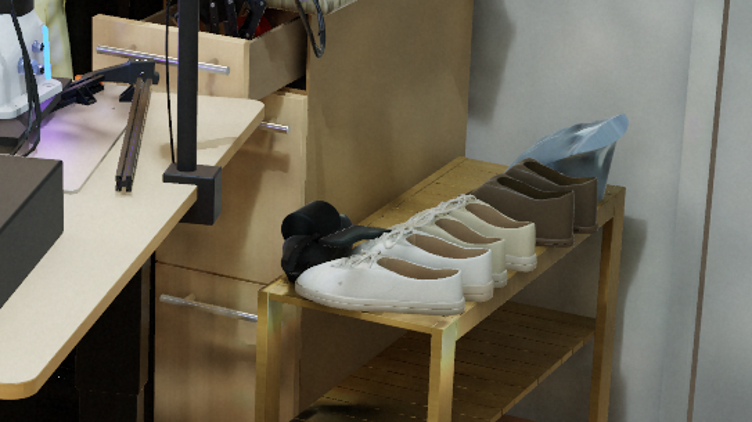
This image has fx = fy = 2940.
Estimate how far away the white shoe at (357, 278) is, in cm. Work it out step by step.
Real size ~ 22.7 cm
Opposite edges: (300, 275), (462, 286)
Apparent size = sqrt((462 - 300)**2 + (286 - 275)**2) = 162 px
Distance = focal length * real size / apparent size = 2940 * 22.7 / 162 = 412.0 cm
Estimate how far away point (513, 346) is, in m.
4.538
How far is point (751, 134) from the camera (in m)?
4.467
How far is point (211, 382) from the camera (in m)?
4.365
